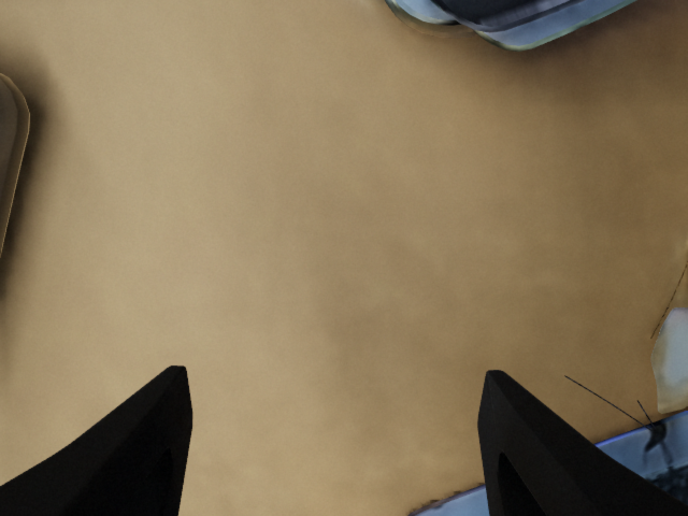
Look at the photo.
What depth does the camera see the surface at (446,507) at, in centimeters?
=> 19.5 cm.
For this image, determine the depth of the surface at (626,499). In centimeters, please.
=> 7.0 cm or so.
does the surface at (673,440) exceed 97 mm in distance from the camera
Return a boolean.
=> True
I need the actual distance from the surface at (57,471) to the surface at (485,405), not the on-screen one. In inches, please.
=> Estimated: 2.8 in.
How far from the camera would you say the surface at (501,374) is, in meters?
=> It's about 0.109 m away.
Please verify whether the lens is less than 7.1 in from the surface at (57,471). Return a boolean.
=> True
